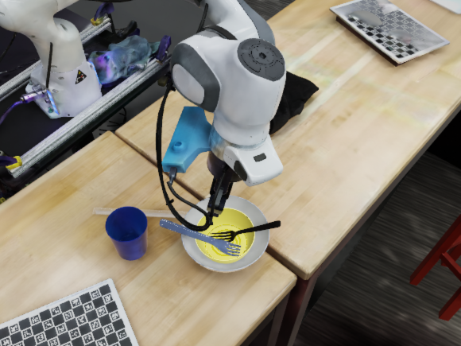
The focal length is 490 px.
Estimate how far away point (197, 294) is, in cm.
96.7
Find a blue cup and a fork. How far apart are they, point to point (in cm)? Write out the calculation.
Blue cup: pixel (132, 223), depth ~ 101.8 cm
Fork: pixel (195, 235), depth ~ 96.7 cm
Offset across the image ~ 13.5 cm
Depth offset = 101.8 - 96.7 = 5.1 cm
Distance = sqrt(offset across the image**2 + depth offset**2) = sqrt(13.5**2 + 5.1**2) = 14.4 cm
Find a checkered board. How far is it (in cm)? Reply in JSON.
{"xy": [377, 17], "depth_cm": 145.9}
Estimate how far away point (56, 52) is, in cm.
116.8
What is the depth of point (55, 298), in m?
0.966
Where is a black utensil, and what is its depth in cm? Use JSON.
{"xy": [249, 230], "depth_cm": 96.6}
